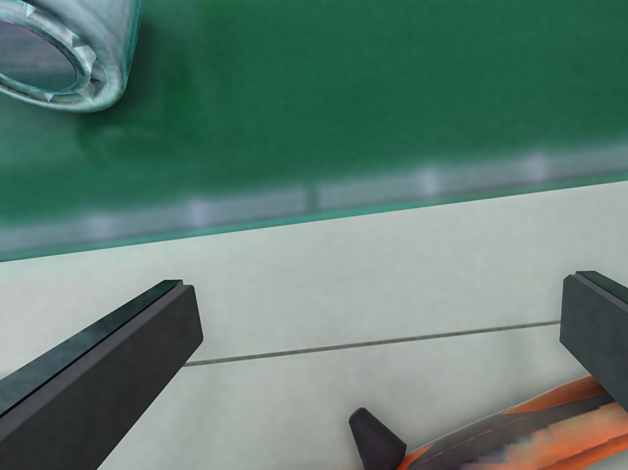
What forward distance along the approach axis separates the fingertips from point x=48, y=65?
about 6.5 centimeters
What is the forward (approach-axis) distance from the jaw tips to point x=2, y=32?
about 5.4 centimeters
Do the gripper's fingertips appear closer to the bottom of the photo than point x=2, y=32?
yep
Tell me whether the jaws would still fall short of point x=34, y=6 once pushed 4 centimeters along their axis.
yep
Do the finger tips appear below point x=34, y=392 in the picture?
nope
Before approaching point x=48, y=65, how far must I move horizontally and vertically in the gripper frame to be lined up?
11.5 centimeters to the left, then 6.1 centimeters up
